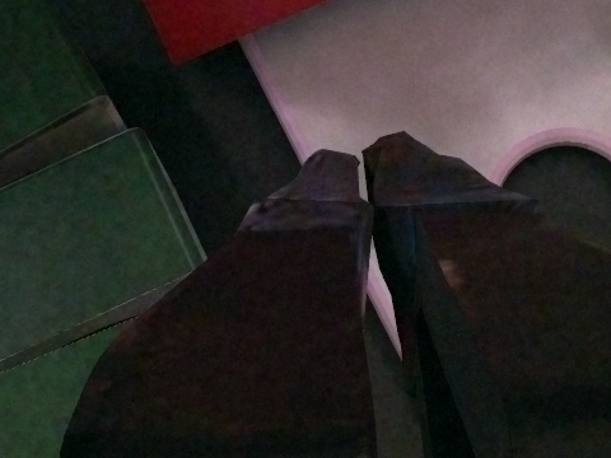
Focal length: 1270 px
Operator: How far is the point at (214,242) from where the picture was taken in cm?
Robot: Approx. 20.1 centimeters.
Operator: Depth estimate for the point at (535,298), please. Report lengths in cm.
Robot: Approx. 9.6 centimeters.
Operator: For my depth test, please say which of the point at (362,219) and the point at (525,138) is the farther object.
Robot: The point at (525,138).
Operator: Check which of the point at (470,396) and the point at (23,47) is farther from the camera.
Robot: The point at (23,47).
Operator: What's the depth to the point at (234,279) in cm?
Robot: Approx. 10.5 centimeters.
